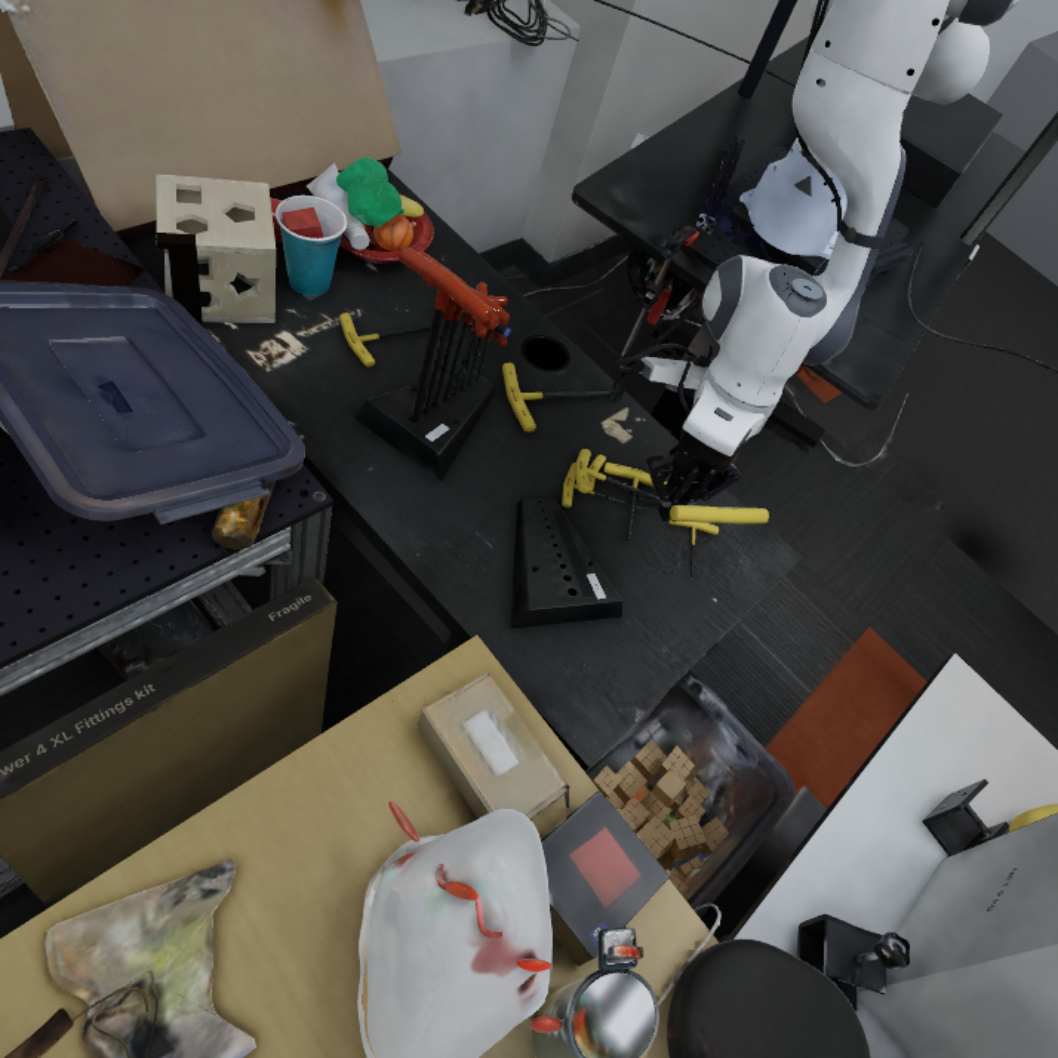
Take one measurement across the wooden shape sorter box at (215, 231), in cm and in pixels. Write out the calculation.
True size ≈ 19.4 cm
Edge pixels: (215, 179), (215, 321)
Apparent size = 321 - 179 = 142 px
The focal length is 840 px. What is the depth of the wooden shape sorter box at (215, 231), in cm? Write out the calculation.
Depth = focal length * true size / apparent size = 840 * 19.4 / 142 = 114.8 cm
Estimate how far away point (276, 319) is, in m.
1.245
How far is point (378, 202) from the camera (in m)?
1.272
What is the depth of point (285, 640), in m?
1.071
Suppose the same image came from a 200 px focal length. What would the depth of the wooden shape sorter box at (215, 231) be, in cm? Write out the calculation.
Depth = focal length * true size / apparent size = 200 * 19.4 / 142 = 27.3 cm
